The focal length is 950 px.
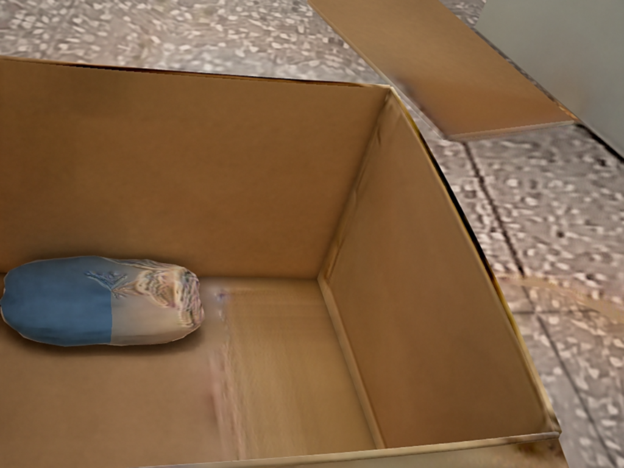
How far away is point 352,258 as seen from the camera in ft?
3.536

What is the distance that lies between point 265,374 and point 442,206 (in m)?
0.296

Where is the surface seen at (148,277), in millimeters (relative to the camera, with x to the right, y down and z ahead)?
(-181, 48, 1050)

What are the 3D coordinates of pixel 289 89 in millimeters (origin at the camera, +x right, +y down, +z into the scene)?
(-22, -146, 955)

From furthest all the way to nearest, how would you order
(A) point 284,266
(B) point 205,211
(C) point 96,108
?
1. (A) point 284,266
2. (B) point 205,211
3. (C) point 96,108

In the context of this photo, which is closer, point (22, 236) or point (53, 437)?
point (53, 437)

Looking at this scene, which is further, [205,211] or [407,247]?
[205,211]

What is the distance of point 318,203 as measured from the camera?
1082 mm

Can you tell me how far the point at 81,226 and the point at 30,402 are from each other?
0.198m

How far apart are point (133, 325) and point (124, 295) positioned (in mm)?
38

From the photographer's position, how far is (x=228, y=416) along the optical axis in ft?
3.279

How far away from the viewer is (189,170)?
1.006 metres

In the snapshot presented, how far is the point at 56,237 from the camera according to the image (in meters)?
1.038

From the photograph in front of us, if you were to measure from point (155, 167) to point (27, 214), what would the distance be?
0.482 feet

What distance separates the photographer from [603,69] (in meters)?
1.967

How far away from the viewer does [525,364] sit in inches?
30.01

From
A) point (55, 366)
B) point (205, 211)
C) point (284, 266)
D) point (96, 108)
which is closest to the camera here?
point (96, 108)

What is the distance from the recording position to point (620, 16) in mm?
1903

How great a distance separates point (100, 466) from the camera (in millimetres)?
921

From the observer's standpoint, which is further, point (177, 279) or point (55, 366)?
point (177, 279)

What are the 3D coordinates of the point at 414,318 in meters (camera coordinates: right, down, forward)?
(0.102, 0.084, 0.945)

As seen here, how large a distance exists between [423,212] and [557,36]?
1254 millimetres

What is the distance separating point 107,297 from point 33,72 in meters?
0.262
